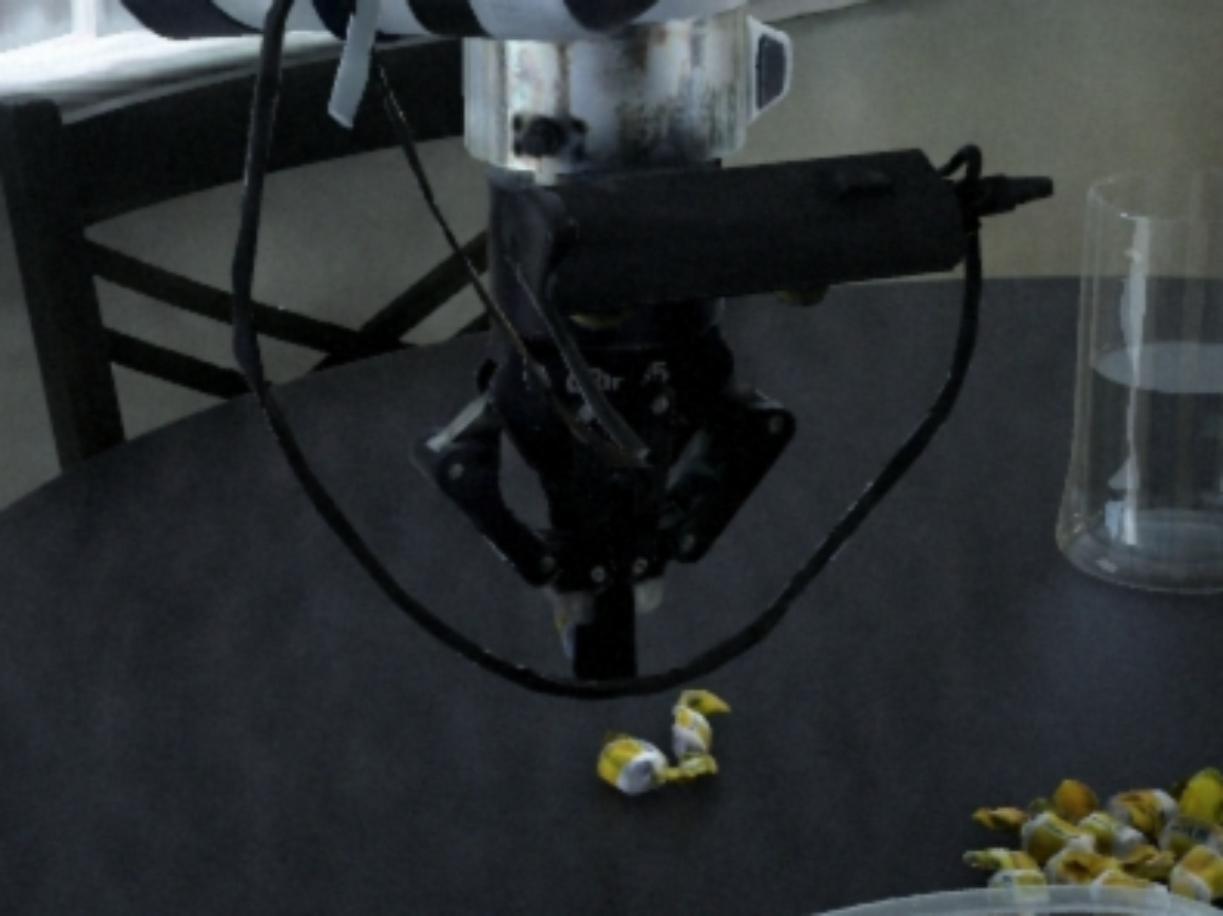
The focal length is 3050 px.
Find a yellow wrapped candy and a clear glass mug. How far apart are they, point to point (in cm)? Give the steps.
Yellow wrapped candy: at (1199, 877), depth ~ 95.8 cm
Clear glass mug: at (1162, 453), depth ~ 119.8 cm
Offset across the image ~ 15.6 cm
Depth offset = 119.8 - 95.8 = 24.0 cm
Distance = sqrt(offset across the image**2 + depth offset**2) = sqrt(15.6**2 + 24.0**2) = 28.6 cm
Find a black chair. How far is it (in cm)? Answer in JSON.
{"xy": [131, 137], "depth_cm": 152.9}
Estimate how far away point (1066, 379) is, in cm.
148.0
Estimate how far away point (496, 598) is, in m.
1.236
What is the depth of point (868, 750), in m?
1.086
